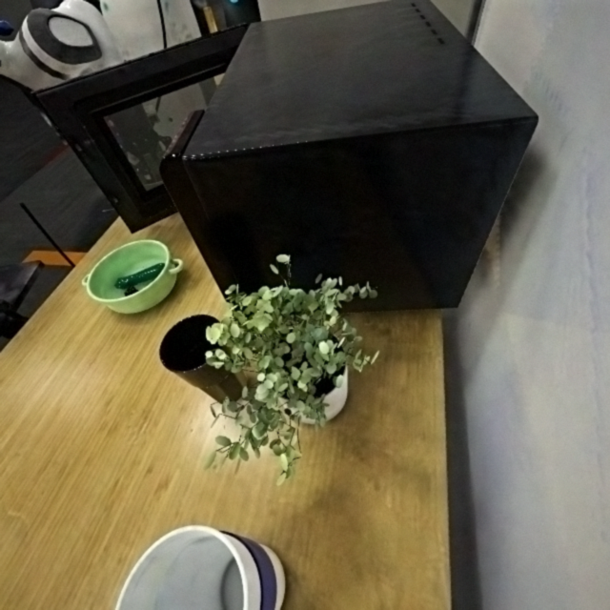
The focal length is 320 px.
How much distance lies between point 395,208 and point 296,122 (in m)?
0.130

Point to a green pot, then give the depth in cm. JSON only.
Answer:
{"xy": [118, 263], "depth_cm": 63.4}

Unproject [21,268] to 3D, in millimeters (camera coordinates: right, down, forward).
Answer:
(-708, -92, 788)

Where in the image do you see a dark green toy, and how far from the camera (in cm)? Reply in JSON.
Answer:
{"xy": [150, 274], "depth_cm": 61.3}

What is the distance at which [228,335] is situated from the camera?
0.277 metres

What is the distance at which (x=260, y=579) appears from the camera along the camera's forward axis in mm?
236

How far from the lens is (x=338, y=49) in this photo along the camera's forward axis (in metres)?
0.428

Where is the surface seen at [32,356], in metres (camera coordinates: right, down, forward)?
(-0.485, 0.093, 0.562)

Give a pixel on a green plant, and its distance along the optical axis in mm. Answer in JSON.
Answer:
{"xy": [286, 359], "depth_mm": 376}

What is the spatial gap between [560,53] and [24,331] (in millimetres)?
886

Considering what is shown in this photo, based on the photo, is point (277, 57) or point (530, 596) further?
point (277, 57)

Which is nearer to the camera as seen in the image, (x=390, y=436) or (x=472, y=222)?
(x=472, y=222)

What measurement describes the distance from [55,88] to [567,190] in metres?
0.686

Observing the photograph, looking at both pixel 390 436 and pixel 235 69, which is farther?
pixel 235 69

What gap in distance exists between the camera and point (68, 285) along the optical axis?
2.193 ft

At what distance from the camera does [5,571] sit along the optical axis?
368 millimetres

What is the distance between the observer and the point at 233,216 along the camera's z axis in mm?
346

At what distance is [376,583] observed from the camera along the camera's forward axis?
312mm

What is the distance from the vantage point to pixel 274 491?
37.5cm

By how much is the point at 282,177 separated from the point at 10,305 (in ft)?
2.374
